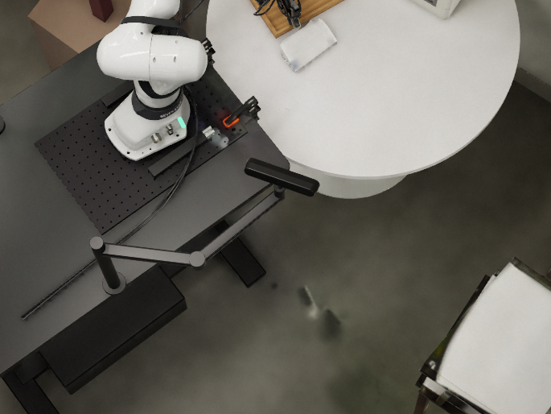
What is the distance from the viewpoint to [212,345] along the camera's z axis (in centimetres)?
421.5

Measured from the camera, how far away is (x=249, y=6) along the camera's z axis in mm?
3775

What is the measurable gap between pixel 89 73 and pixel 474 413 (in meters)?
1.450

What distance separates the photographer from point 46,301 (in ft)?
10.575

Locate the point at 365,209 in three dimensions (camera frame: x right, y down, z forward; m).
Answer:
(0.305, 0.007, 4.366)

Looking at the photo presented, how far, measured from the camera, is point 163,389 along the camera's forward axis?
13.678 feet

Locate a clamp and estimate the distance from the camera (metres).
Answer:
(248, 103), 3.353 metres

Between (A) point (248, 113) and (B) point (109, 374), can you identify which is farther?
(B) point (109, 374)

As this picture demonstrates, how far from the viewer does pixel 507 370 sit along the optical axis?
3.610 meters

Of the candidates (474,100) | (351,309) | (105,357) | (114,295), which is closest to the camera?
(114,295)

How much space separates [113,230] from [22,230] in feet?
0.752

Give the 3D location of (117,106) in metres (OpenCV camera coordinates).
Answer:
(-0.415, -0.262, 3.385)

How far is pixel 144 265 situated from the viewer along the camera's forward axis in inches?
128.43

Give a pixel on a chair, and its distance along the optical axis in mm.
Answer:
(527,317), 3653 mm

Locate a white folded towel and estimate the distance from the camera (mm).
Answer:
[303, 44], 3694 mm

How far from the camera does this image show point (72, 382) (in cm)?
395.0

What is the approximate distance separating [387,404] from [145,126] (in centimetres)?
142.1

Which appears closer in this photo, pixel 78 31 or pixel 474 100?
pixel 474 100

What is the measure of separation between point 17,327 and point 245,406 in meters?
1.141

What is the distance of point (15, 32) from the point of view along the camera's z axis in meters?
4.566
